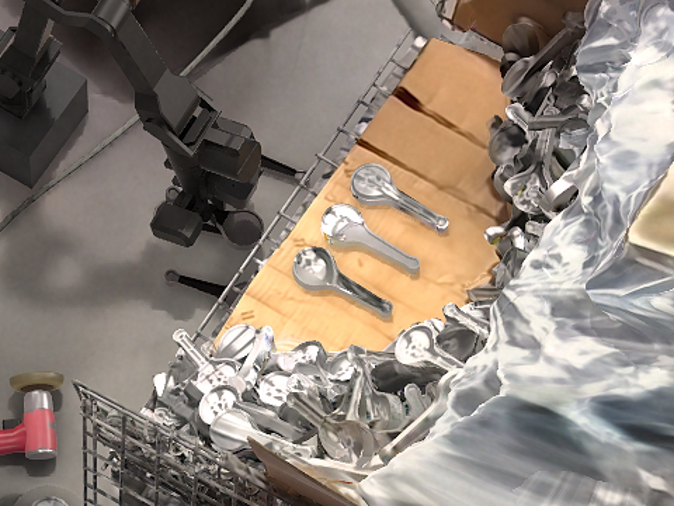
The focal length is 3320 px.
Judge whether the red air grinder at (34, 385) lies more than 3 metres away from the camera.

yes

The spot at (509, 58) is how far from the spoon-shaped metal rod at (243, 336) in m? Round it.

approximately 0.6 metres

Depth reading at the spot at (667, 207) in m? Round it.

approximately 3.7 metres

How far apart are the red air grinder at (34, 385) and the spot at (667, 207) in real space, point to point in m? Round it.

approximately 1.0 metres

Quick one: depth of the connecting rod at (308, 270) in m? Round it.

approximately 4.3 metres

